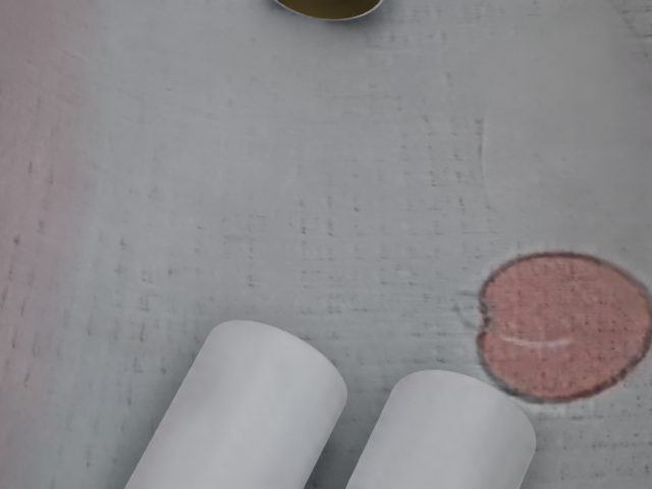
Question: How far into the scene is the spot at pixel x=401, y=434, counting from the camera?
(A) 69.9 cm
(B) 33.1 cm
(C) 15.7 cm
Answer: A

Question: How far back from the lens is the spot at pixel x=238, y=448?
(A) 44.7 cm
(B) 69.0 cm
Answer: B

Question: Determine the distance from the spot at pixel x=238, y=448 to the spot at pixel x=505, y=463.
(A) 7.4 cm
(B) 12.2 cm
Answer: A

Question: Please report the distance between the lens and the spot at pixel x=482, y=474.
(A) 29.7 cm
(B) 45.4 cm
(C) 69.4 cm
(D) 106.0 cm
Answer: C

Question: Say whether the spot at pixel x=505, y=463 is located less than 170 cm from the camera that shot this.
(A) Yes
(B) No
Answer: A

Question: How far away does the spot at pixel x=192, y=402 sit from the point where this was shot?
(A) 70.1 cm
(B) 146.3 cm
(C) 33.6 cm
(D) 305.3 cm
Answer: A

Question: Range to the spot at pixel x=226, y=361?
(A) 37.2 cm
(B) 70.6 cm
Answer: B

